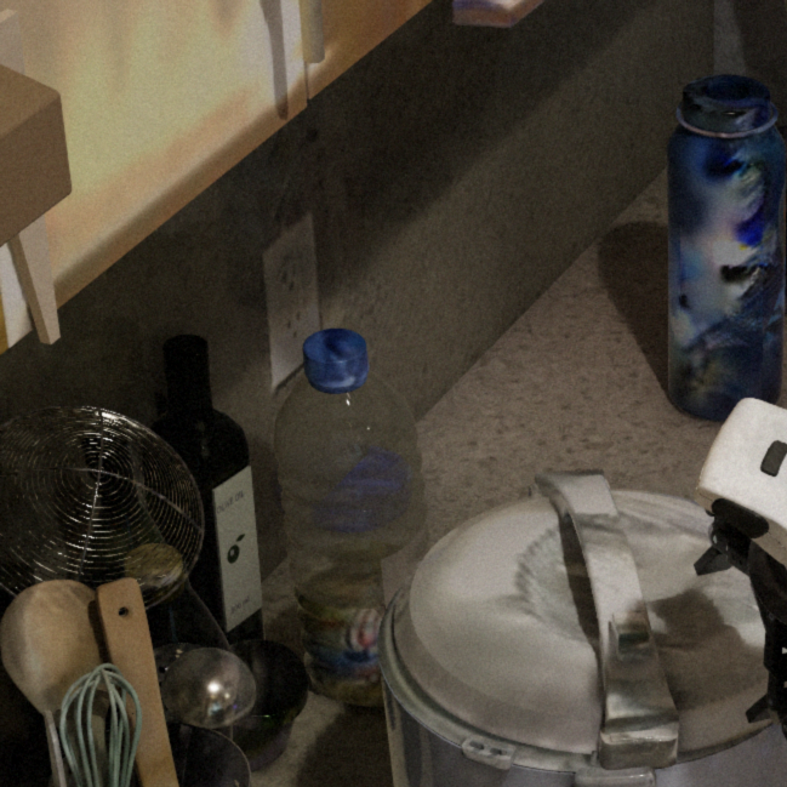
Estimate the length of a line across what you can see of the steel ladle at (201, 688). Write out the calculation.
True size ≈ 5.7 cm
Edge pixels: (161, 688), (255, 688)
Size in the image = 255 − 161 = 94 px
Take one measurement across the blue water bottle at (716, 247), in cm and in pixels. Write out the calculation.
True size ≈ 9.3 cm
Edge pixels: (668, 247), (785, 247)
Size in the image = 785 − 668 = 117 px
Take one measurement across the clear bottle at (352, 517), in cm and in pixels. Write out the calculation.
True size ≈ 10.0 cm
Edge pixels: (283, 526), (427, 508)
Size in the image = √((427 − 283)² + (526 − 508)²) = 145 px
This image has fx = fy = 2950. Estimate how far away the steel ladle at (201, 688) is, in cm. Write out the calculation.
Depth = focal length × true size / size in the image = 2950 × 5.7 / 94 = 178.9 cm
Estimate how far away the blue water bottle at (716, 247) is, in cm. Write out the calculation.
Depth = focal length × true size / size in the image = 2950 × 9.3 / 117 = 234.5 cm
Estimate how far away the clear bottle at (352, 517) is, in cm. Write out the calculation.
Depth = focal length × true size / size in the image = 2950 × 10.0 / 145 = 203.4 cm
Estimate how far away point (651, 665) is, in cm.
171.6
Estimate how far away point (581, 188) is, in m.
2.599
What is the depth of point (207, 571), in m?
2.046
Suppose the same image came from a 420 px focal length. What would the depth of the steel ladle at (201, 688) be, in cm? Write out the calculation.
Depth = focal length × true size / size in the image = 420 × 5.7 / 94 = 25.5 cm
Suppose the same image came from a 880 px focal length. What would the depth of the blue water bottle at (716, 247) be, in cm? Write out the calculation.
Depth = focal length × true size / size in the image = 880 × 9.3 / 117 = 69.9 cm
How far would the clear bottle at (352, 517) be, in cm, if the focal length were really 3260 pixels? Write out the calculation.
Depth = focal length × true size / size in the image = 3260 × 10.0 / 145 = 224.8 cm
